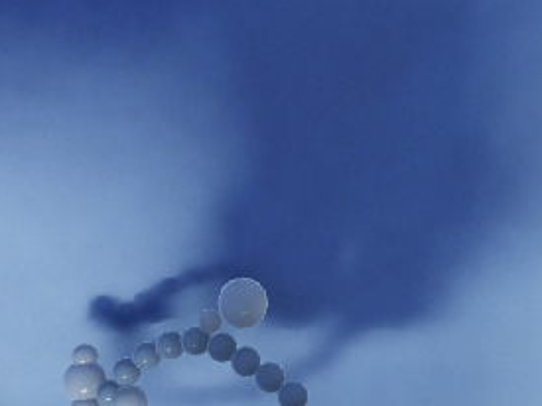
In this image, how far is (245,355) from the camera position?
153mm

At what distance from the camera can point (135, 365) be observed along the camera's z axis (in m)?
0.163

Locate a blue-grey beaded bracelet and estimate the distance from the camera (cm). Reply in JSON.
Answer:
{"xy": [87, 391], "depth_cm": 16.4}

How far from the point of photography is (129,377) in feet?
0.531

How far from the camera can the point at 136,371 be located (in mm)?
163
